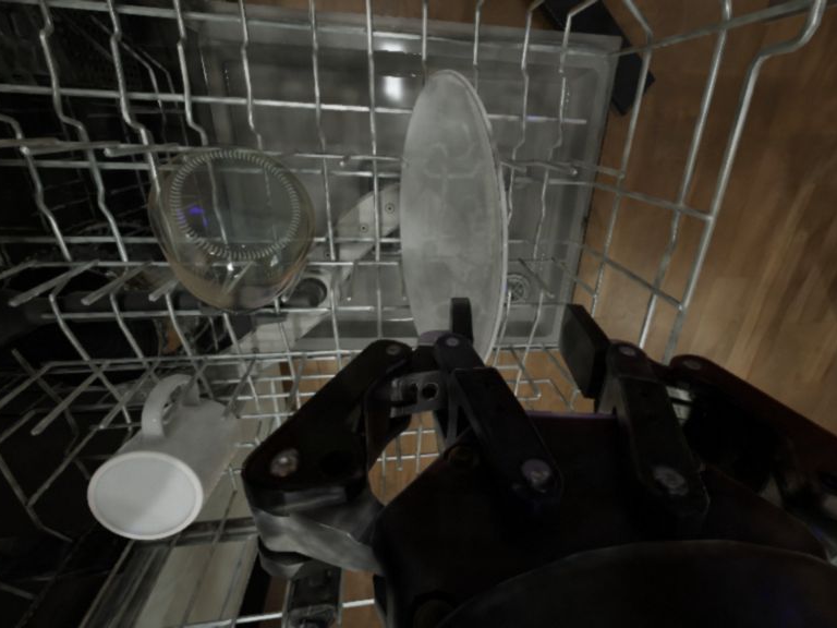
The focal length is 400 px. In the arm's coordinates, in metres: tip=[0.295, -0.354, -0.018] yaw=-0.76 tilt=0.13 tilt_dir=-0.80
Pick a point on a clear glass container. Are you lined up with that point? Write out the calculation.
Clear glass container: at (266, 214)
Where the gripper would land: (499, 298)
Error right in the image ≈ -0.116 m
Error up in the image ≈ 0.028 m
Image right, in the arm's axes = (cos(yaw), sin(yaw)) = (cos(-0.76), sin(-0.76)) = (0.725, -0.689)
Image up, in the arm's axes = (-sin(yaw), cos(yaw)) = (0.689, 0.725)
Move = error right · image right + error up · image up = -0.116 · (0.725, -0.689) + 0.028 · (0.689, 0.725) = (-0.065, 0.100) m
Goal = tip + move = (0.295, -0.354) + (-0.065, 0.100) = (0.230, -0.254) m
Length of the move = √((-0.065)² + 0.100²) = 0.119 m
Lined up (within 0.02 m)? 0.119 ≥ 0.02, so no
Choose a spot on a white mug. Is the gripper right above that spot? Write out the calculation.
White mug: at (153, 461)
Where the gripper would land: (499, 298)
Error right in the image ≈ -0.238 m
Error up in the image ≈ -0.179 m
Image right, in the arm's axes = (cos(yaw), sin(yaw)) = (cos(-0.76), sin(-0.76)) = (0.725, -0.689)
Image up, in the arm's axes = (-sin(yaw), cos(yaw)) = (0.689, 0.725)
Move = error right · image right + error up · image up = -0.238 · (0.725, -0.689) + (-0.179) · (0.689, 0.725) = (-0.296, 0.034) m
Goal = tip + move = (0.295, -0.354) + (-0.296, 0.034) = (-0.001, -0.320) m
Length of the move = √((-0.296)² + 0.034²) = 0.298 m
Lined up (within 0.02 m)? 0.298 ≥ 0.02, so no
